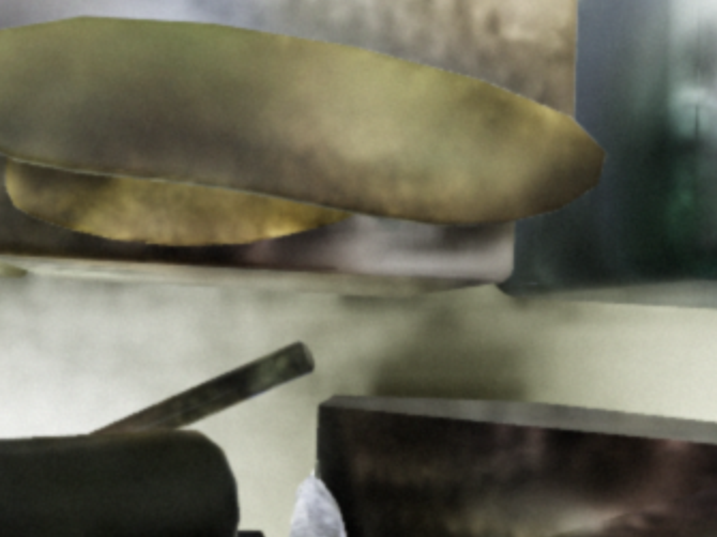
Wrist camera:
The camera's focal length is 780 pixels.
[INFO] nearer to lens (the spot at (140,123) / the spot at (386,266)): The spot at (140,123).
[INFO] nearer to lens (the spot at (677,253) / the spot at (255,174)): The spot at (255,174).
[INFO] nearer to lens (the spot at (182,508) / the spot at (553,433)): The spot at (182,508).
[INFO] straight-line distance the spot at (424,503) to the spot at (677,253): 8.3 cm.
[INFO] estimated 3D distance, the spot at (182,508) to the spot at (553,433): 6.1 cm.
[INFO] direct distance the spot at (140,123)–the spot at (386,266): 6.7 cm.
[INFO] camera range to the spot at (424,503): 12.8 cm.
